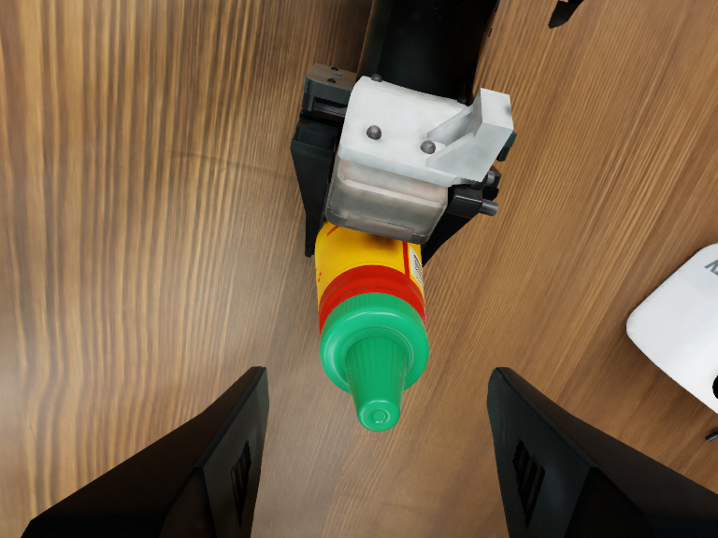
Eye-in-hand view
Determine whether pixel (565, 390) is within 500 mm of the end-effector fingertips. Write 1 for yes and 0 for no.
1
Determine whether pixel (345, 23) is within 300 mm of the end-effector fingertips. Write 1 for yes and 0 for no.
1
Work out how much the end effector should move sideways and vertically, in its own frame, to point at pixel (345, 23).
left: 14 mm, up: 117 mm
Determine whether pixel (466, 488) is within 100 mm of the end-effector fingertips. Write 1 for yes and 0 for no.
0
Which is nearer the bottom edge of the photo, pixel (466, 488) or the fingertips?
pixel (466, 488)
